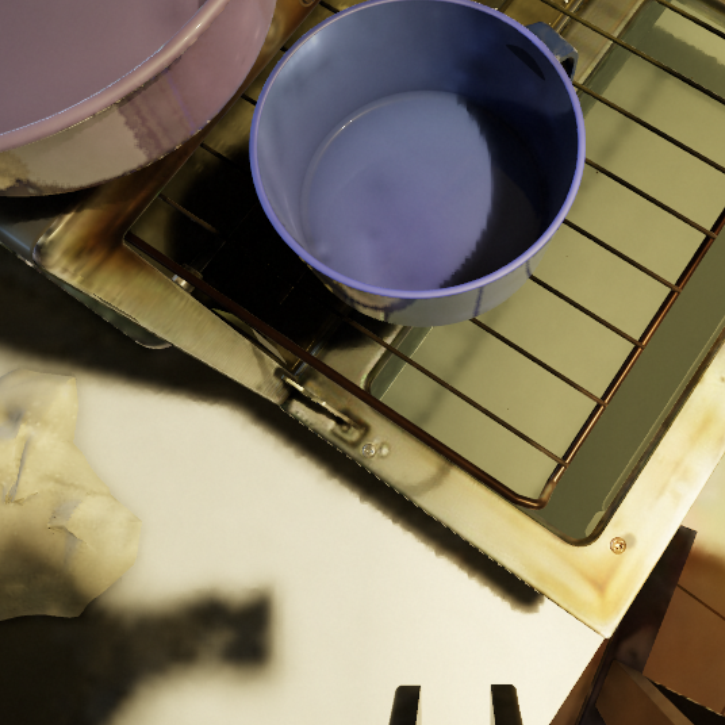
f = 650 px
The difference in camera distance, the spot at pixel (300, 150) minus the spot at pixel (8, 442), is -15.0 centimeters.
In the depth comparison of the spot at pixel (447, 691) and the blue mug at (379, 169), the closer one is the blue mug at (379, 169).
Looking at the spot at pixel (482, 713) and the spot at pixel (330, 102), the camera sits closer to the spot at pixel (330, 102).
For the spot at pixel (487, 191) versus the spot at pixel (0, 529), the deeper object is the spot at pixel (0, 529).
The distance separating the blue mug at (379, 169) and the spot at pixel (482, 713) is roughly 28.9 centimeters.
